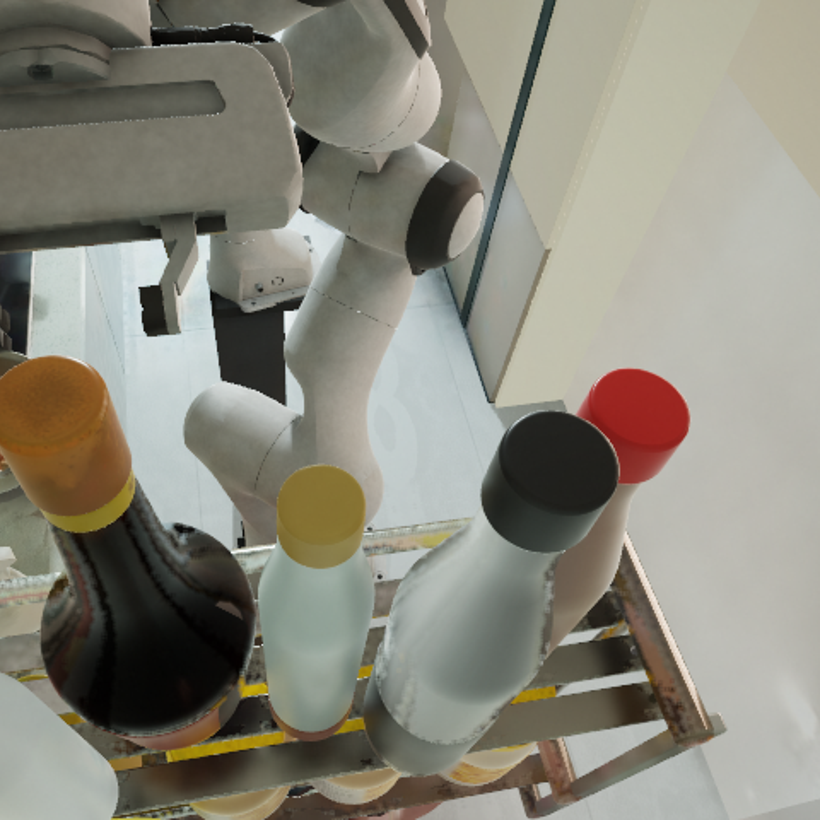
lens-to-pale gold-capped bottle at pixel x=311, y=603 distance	0.265 m
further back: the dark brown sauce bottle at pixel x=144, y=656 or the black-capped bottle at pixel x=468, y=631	The dark brown sauce bottle
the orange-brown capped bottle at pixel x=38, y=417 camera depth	0.205 m
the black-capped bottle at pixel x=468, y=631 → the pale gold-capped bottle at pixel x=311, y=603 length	0.053 m
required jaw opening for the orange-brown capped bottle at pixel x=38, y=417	0.031 m
